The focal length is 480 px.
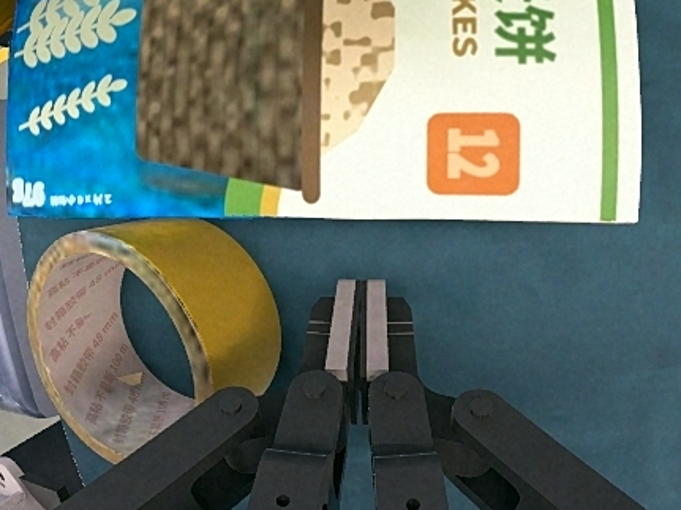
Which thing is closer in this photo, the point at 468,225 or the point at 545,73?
the point at 545,73

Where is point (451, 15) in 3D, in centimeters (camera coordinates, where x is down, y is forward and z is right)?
(-5.8, 10.4, 2.6)

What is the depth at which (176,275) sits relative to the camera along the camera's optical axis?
0.142 m

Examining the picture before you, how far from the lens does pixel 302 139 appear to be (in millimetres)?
120

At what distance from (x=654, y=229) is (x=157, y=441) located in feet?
0.532

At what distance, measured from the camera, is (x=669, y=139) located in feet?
0.443

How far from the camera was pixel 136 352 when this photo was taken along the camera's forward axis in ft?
0.703

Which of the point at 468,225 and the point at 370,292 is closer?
the point at 370,292

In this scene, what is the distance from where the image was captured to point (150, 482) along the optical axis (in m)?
0.084

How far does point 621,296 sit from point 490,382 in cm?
5.7

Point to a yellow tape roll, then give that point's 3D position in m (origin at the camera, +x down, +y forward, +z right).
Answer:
(221, 311), at (0.018, 0.151, -0.038)

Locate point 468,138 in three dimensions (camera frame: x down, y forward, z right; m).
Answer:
(-0.027, 0.108, 0.030)

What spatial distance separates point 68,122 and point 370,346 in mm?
123

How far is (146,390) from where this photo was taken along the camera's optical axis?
201 mm

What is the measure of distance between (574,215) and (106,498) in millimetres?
119

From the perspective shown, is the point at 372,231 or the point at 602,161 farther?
the point at 372,231

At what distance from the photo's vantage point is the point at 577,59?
97mm

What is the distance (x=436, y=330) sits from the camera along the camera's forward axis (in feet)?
0.560
